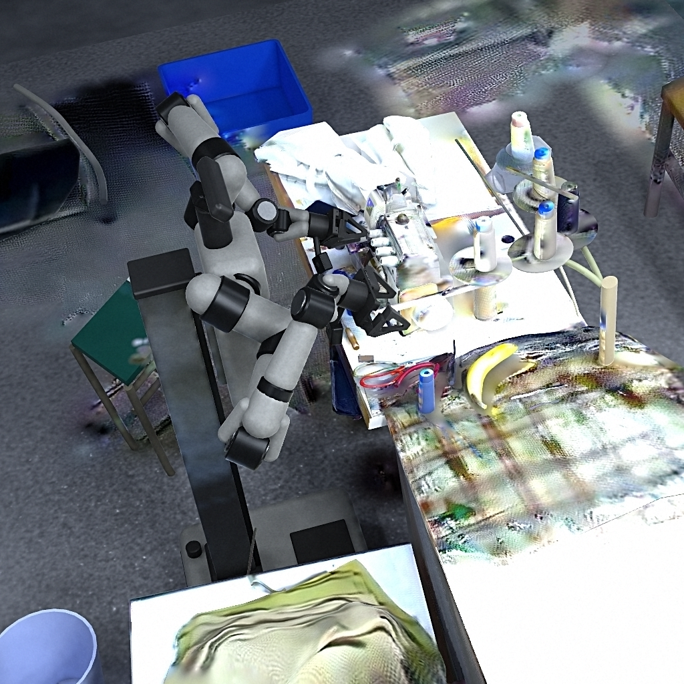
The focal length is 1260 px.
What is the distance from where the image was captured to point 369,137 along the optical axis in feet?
11.358

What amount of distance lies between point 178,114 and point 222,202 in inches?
16.10

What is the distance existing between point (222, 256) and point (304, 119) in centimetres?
237.2

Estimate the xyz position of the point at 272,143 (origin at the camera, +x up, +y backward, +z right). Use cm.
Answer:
(56.1, -355.5, -19.5)

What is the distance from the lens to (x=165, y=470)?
147.05 inches

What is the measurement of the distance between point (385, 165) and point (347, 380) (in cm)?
69.0

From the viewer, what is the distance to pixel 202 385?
8.757 feet

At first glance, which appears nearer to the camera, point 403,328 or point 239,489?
point 403,328

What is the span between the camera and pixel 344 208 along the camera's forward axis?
3.324 metres

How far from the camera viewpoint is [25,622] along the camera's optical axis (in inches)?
121.80

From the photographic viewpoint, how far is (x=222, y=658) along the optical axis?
8.487ft

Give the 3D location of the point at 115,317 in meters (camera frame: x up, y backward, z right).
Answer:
(0.070, -3.614, -0.649)

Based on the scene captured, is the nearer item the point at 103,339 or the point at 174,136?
the point at 174,136

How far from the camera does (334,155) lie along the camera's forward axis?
11.026 feet

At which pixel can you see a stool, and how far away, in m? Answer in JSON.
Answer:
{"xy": [109, 327], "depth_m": 3.585}

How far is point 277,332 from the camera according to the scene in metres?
2.411

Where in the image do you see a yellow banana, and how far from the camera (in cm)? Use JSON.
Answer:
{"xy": [474, 379], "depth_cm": 276.3}

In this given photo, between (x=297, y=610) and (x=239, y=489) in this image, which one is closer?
(x=297, y=610)

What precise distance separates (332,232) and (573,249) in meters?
0.533
